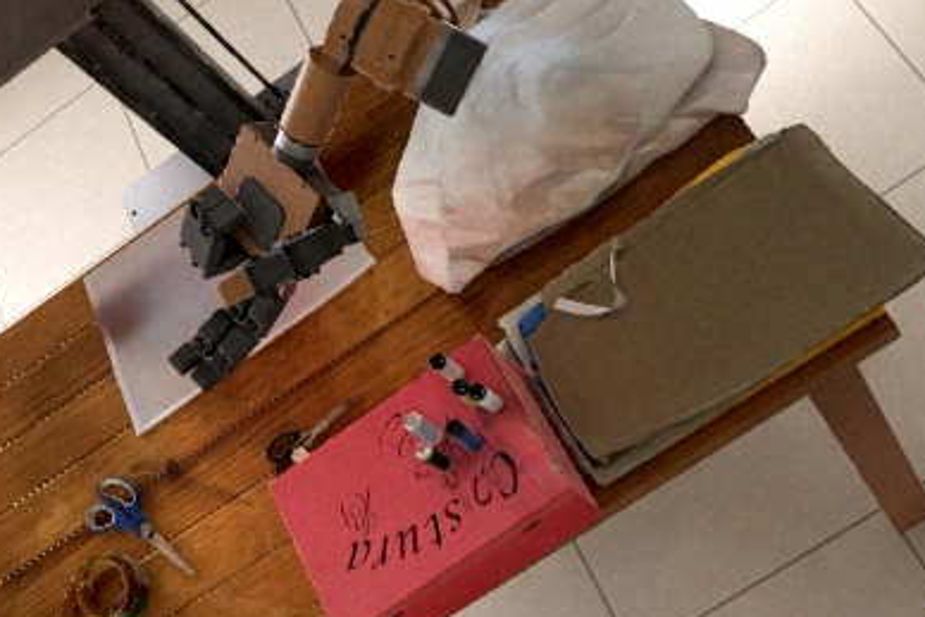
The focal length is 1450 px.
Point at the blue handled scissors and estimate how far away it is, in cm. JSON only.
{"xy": [89, 520], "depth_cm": 186.9}
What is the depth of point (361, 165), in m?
1.91
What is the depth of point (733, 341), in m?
1.52
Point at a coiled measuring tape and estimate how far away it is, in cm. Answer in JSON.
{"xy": [132, 603], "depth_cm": 179.4}
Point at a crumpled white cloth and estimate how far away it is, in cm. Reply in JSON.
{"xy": [508, 175], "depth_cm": 169.5}
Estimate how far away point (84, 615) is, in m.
1.80
